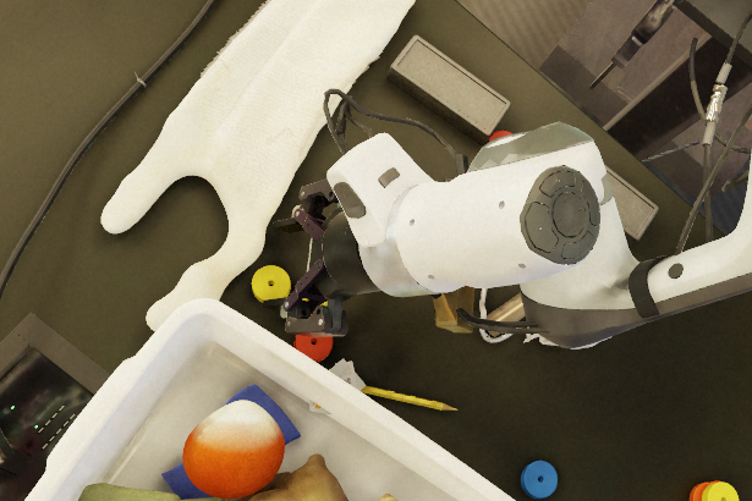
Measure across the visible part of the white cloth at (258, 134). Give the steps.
Actual size ≈ 12.7 cm
Opposite edges: (193, 88), (300, 164)
Size in the image = √((300 − 193)² + (164 − 88)²) = 131 px
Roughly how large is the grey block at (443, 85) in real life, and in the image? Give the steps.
Actual size ≈ 12.5 cm
Opposite edges: (399, 55), (497, 124)
Size in the image = √((497 − 399)² + (124 − 55)²) = 120 px
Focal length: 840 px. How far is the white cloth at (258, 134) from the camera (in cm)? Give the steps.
Depth = focal length × actual size ÷ size in the image = 840 × 12.7 ÷ 131 = 81.4 cm
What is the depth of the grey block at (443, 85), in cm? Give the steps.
Depth = focal length × actual size ÷ size in the image = 840 × 12.5 ÷ 120 = 87.5 cm
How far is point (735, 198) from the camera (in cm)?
185.3
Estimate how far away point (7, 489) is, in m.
0.720
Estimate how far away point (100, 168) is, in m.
0.800
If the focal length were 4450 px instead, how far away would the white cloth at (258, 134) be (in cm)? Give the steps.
Depth = focal length × actual size ÷ size in the image = 4450 × 12.7 ÷ 131 = 431.4 cm
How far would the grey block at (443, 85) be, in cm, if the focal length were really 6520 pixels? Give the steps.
Depth = focal length × actual size ÷ size in the image = 6520 × 12.5 ÷ 120 = 679.2 cm
